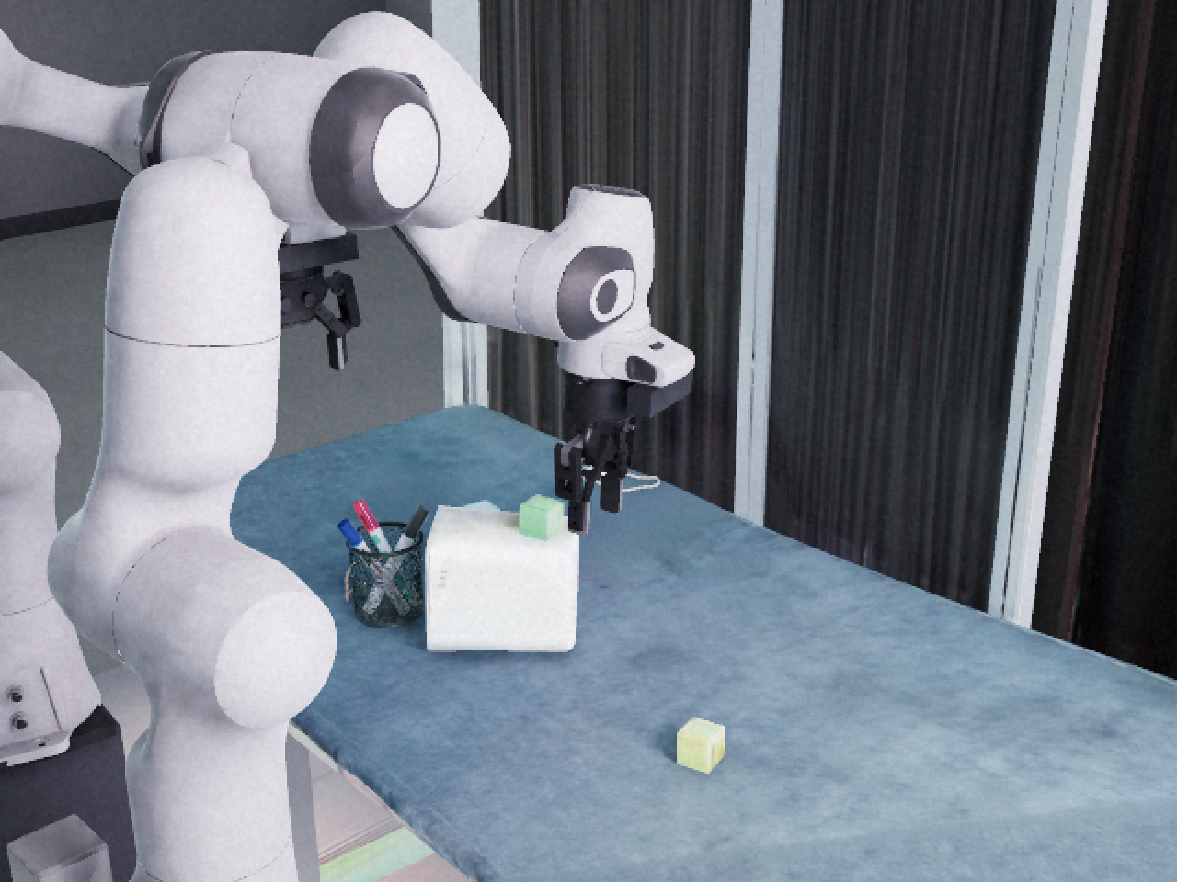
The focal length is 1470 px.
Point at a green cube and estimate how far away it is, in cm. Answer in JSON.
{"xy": [536, 511], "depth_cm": 158.4}
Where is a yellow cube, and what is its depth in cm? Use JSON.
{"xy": [696, 752], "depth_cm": 140.0}
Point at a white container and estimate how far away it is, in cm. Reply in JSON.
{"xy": [523, 609], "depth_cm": 158.9}
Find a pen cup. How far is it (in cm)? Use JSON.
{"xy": [387, 612], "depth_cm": 166.5}
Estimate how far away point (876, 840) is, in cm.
130.4
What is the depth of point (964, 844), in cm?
129.8
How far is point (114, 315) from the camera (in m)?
0.917
